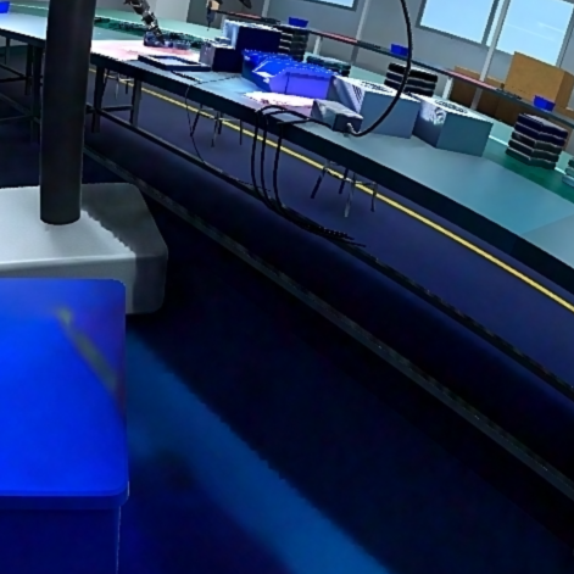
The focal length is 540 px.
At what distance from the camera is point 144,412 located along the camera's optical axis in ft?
4.24

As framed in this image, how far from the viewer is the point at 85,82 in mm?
1360

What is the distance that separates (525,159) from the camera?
125.0 centimetres

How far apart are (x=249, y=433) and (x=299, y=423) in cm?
14.4

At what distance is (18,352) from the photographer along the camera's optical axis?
3.000ft

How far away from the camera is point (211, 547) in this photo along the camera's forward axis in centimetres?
100.0

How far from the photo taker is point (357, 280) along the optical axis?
83.92 inches

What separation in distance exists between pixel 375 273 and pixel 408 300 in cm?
20.6

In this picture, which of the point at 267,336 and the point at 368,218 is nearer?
the point at 267,336

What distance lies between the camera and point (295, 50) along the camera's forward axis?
1.74 metres

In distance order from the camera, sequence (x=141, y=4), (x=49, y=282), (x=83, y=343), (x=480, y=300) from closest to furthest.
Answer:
(x=83, y=343)
(x=49, y=282)
(x=141, y=4)
(x=480, y=300)

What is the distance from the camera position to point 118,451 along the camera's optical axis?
0.78 meters

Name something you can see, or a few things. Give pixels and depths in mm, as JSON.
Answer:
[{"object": "blue crate", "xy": [3, 358], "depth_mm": 891}, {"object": "grey box", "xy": [447, 120], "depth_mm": 1068}]

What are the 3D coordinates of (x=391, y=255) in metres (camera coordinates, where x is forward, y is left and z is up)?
(2.422, -0.477, 0.149)

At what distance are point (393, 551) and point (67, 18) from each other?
1534mm

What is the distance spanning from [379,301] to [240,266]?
0.54 metres

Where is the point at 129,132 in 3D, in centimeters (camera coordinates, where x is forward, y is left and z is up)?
(331.0, 101.1, 102.4)

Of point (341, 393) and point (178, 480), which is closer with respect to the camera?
point (178, 480)
